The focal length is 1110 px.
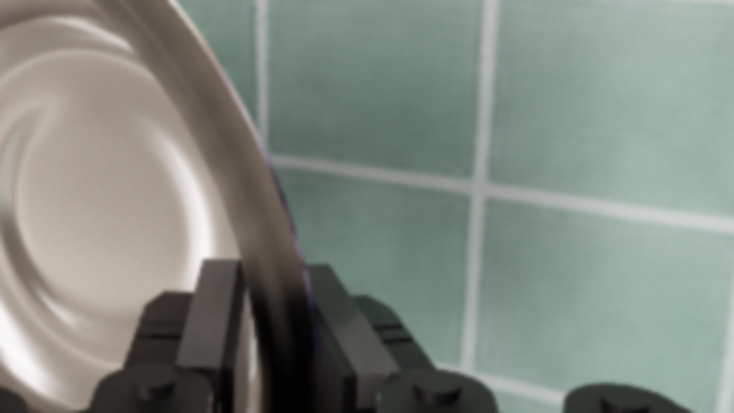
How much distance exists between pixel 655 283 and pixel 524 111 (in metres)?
0.038

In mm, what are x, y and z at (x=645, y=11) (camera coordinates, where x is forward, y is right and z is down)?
(190, 46, -32)

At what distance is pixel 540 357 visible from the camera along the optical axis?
21.4 centimetres

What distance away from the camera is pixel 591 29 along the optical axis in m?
0.195

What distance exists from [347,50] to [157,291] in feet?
0.198

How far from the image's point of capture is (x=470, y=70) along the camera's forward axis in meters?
0.206

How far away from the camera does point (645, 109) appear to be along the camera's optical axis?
19.4 cm

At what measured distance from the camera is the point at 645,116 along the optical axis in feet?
0.638

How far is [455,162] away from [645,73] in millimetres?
39

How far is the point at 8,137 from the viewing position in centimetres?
20.0

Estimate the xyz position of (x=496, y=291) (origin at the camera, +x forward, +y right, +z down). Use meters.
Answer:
(0.215, 0.025, 0.016)

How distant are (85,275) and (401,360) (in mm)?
87

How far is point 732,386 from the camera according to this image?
200mm

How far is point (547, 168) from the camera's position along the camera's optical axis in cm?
20.5

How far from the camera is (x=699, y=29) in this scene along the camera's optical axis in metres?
0.187

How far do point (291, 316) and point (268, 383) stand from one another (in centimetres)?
1.1

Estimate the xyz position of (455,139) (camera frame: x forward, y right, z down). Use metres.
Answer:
(0.211, 0.016, -0.013)

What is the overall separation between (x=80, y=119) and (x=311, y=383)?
82 mm
